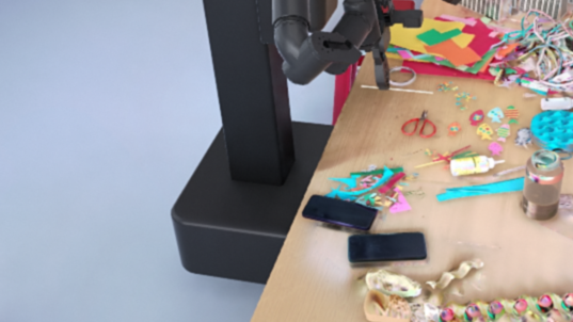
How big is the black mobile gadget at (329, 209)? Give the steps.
Real span ≈ 16.6 cm
Edges: (305, 205), (374, 219)
Apparent span = √((374 - 305)² + (219 - 205)²) = 70 px
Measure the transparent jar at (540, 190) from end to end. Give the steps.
Real span ≈ 16.2 cm
Edges: (533, 219), (551, 150)
Apparent span = √((551 - 533)² + (219 - 150)²) = 71 px
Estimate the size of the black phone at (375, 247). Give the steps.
Real span ≈ 16.6 cm
Edges: (347, 249), (425, 245)
Apparent span = √((425 - 347)² + (249 - 245)²) = 78 px
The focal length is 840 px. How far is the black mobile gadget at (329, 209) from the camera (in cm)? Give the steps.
Depth = focal length × real span / apparent span = 840 × 16.6 / 70 = 199.2 cm
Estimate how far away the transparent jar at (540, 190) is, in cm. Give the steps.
Depth = focal length × real span / apparent span = 840 × 16.2 / 71 = 191.7 cm
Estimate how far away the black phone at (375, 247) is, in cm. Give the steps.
Depth = focal length × real span / apparent span = 840 × 16.6 / 78 = 178.8 cm
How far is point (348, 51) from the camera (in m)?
1.838
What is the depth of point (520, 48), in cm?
241.9
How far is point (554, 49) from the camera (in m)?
2.375
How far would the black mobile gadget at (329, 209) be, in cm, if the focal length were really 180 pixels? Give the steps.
Depth = focal length × real span / apparent span = 180 × 16.6 / 70 = 42.7 cm
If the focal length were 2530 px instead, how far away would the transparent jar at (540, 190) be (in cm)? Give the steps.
Depth = focal length × real span / apparent span = 2530 × 16.2 / 71 = 577.3 cm
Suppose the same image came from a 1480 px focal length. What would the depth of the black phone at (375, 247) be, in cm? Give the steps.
Depth = focal length × real span / apparent span = 1480 × 16.6 / 78 = 315.0 cm
